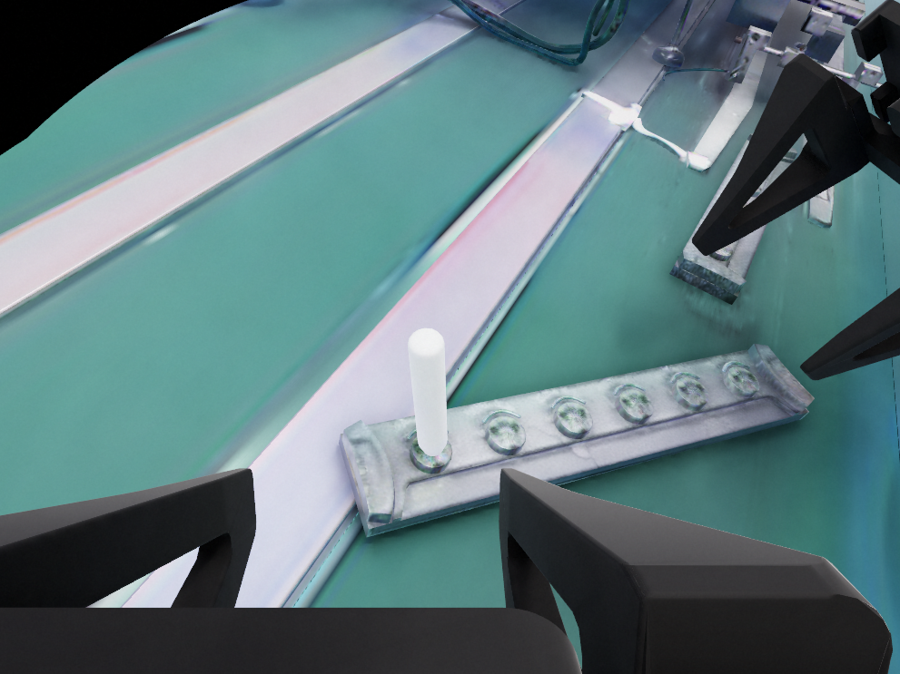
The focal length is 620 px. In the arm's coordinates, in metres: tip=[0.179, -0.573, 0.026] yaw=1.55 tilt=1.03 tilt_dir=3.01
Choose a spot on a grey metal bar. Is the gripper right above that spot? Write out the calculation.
Grey metal bar: at (549, 449)
Spot straight below the gripper: (345, 650)
Offset right in the picture ≈ 0.073 m
Offset up in the picture ≈ 0.073 m
Picture right, in the arm's axes = (cos(yaw), sin(yaw)) = (cos(1.55), sin(1.55)) = (0.021, 1.000)
Picture up, in the arm's axes = (-sin(yaw), cos(yaw)) = (-1.000, 0.021)
Move = offset right · picture right + offset up · picture up = 0.073 · (0.021, 1.000) + 0.073 · (-1.000, 0.021) = (-0.071, 0.075) m
New position = tip + move = (0.179, -0.573) + (-0.071, 0.075) = (0.108, -0.498) m
Distance to move = √((-0.071)² + 0.075²) = 0.103 m
Lined up (within 0.02 m)? 0.103 ≥ 0.02, so no
